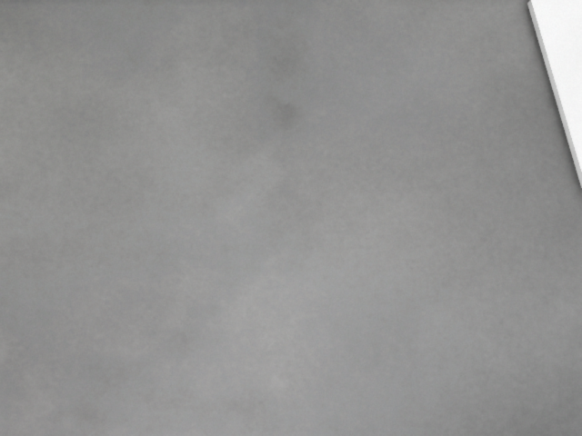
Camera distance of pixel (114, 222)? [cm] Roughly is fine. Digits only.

37

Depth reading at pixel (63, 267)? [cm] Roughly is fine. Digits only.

37

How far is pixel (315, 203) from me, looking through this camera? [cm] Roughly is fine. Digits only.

38

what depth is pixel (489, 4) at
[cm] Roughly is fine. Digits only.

40

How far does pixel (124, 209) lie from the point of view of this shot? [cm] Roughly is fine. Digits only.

38

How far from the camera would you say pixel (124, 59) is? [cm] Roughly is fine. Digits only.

39

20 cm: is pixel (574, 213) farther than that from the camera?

yes

